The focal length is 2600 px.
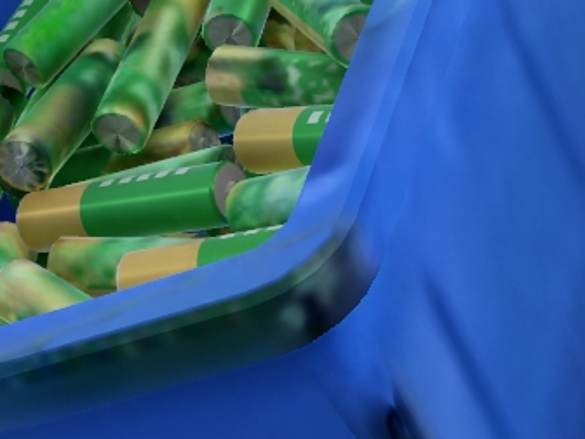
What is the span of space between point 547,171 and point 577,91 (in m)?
0.018

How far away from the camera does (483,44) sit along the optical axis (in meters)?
0.319

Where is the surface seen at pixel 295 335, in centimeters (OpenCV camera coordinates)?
(0.0, 1.2, 26.3)

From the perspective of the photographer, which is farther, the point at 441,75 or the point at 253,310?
the point at 441,75

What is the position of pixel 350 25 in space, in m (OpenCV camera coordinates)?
(0.009, -0.031, 0.416)

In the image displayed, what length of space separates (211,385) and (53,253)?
0.137m

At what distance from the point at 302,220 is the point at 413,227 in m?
0.029

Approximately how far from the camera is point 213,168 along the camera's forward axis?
41.2 centimetres

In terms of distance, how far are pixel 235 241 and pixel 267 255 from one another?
0.410 ft

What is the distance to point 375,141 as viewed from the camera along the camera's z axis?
0.272 m

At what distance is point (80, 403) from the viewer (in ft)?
0.912

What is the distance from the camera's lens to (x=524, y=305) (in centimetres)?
31.7

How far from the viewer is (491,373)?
0.305m

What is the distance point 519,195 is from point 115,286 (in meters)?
0.106

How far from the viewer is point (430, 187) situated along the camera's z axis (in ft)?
0.981

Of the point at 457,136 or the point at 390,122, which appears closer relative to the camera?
the point at 390,122

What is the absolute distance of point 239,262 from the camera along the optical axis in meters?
0.267

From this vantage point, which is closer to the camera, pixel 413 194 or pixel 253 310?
pixel 253 310

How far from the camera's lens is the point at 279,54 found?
0.432 metres

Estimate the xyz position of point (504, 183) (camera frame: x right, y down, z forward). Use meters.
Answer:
(0.026, -0.004, 0.318)

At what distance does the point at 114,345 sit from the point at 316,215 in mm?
25
